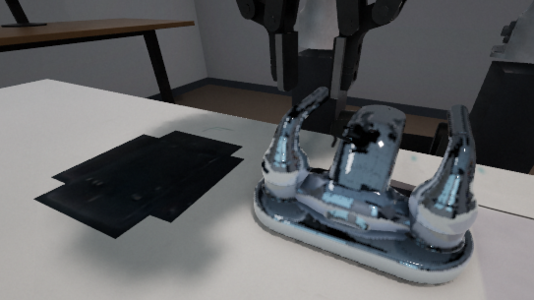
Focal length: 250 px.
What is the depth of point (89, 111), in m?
0.346
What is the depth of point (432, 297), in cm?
13.1
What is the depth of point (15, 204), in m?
0.190
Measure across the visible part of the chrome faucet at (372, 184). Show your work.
Real span ≈ 11.7 cm
Edges: (261, 170), (475, 198)
Span in the image = √((475 − 261)² + (198 − 170)²) = 216 px
